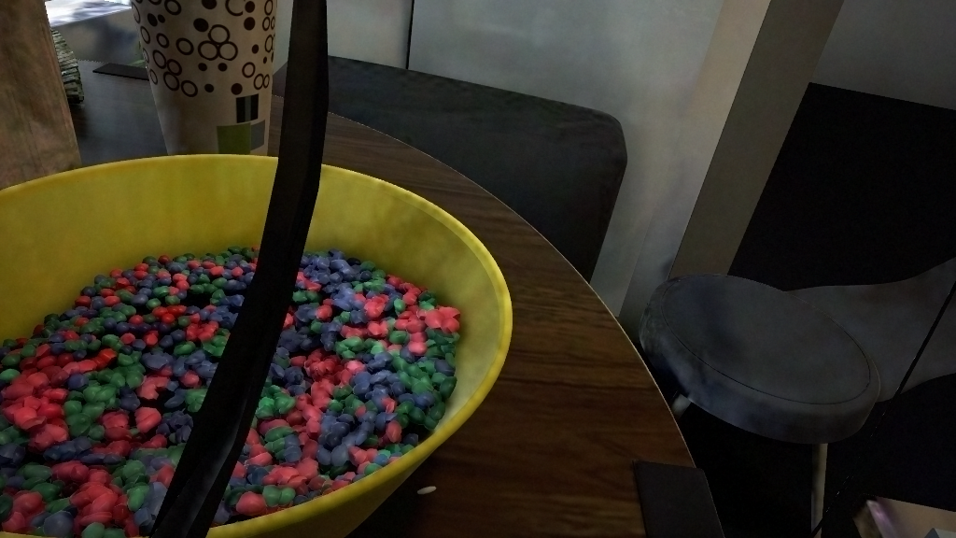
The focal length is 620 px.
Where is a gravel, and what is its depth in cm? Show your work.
Position in the image: (426, 318)
Edges: (333, 348), (456, 319)
Size in pixels = √((456 - 333)² + (348 - 319)²) = 126 px
Real size ≈ 4.4 cm
Distance from the camera = focal length · real size / size in pixels = 620 · 4.4 / 126 = 21.7 cm
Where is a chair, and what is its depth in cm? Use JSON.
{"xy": [785, 367], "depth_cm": 130.6}
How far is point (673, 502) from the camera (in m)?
0.218
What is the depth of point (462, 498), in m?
0.210
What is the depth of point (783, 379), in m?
1.267
